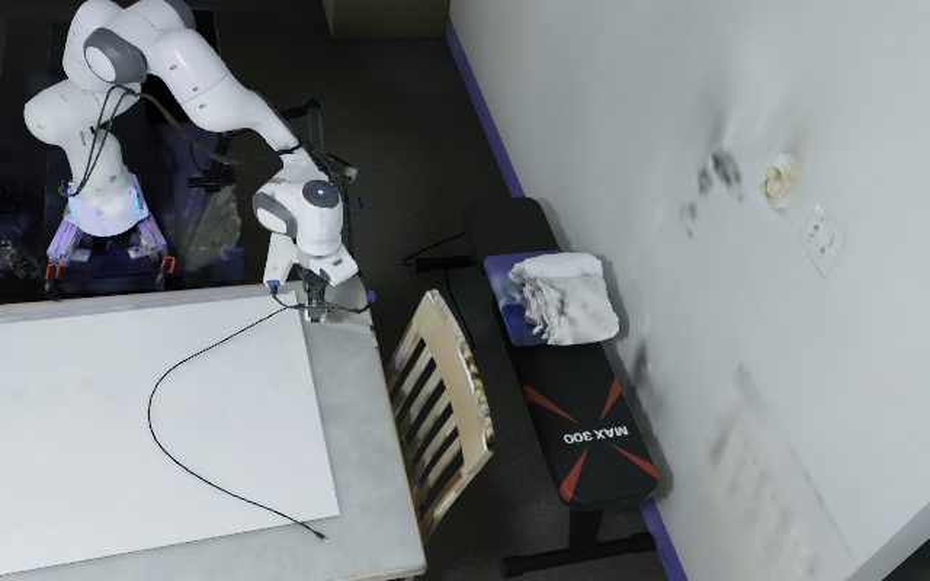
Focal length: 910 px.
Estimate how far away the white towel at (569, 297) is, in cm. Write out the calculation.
Actual size: about 23.7 cm
Endpoints: (526, 311), (605, 287)
Size in pixels = sqrt((605 - 526)^2 + (311 - 287)^2) = 83 px
Distance = focal length * actual size / size in pixels = 910 * 23.7 / 83 = 259.8 cm
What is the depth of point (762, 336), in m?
2.078
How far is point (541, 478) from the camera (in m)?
2.796
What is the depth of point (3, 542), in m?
1.654
